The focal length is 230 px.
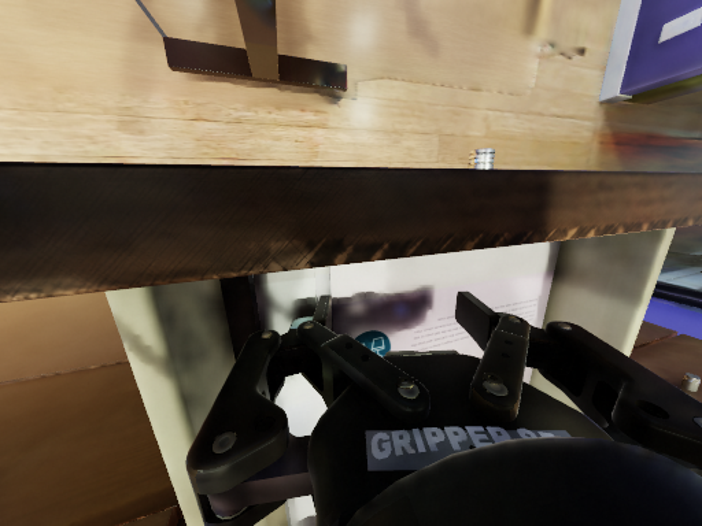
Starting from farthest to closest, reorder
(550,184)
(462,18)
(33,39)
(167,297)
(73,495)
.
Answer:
(462,18) → (33,39) → (73,495) → (167,297) → (550,184)

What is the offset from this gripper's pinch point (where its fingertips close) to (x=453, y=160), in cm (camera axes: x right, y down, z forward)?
(52.9, -58.4, 106.8)

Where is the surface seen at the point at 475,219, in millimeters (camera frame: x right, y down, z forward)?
(25, -9, 46)

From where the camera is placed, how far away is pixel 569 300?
201mm

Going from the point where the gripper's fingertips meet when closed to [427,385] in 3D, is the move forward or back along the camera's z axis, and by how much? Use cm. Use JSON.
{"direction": "back", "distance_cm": 9.3}

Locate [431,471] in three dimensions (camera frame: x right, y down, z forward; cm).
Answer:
(1.2, 3.1, 3.4)

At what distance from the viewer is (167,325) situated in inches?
2.97

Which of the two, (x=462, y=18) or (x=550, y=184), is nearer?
(x=550, y=184)

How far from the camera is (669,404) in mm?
64

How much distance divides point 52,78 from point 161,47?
348 mm

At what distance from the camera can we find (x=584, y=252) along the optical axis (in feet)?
0.62

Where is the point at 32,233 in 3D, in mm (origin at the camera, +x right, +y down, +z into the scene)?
(-38, -4, 27)

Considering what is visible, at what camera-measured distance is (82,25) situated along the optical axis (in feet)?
2.39

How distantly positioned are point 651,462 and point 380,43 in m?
1.38

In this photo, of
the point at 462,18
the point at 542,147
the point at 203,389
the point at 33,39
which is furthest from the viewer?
the point at 542,147

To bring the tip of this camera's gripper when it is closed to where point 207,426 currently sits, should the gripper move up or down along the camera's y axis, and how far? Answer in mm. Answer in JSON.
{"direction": "down", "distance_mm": 18}

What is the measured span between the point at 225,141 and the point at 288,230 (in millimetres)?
1120

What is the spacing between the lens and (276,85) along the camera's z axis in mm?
918

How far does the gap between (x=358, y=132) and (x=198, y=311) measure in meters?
1.15

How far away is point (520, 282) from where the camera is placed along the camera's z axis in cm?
20.1

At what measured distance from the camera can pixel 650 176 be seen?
6.0cm

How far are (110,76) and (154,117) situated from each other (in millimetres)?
154

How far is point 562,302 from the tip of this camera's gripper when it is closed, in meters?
0.17

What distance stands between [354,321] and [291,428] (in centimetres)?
10.0

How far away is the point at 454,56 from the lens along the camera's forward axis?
1099mm

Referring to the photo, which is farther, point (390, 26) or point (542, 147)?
point (542, 147)

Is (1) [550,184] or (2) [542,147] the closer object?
(1) [550,184]
